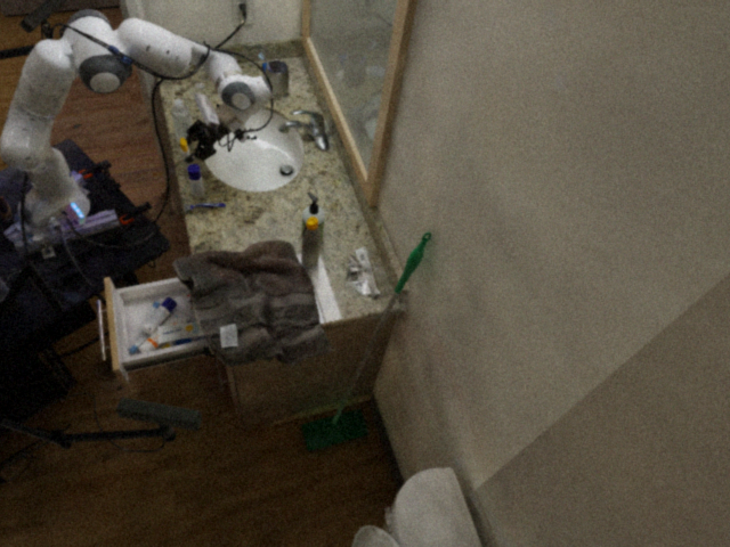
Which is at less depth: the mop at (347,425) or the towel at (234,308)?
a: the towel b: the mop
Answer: a
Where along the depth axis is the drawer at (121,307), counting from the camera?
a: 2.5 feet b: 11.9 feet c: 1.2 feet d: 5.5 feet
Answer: d
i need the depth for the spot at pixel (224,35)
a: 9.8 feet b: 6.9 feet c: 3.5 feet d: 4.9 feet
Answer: b
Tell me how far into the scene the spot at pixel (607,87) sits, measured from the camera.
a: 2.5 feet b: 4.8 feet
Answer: a
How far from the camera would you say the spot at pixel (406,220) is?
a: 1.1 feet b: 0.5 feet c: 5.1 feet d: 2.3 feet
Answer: c
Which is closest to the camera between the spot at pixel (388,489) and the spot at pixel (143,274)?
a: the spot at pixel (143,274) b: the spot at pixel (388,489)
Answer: b
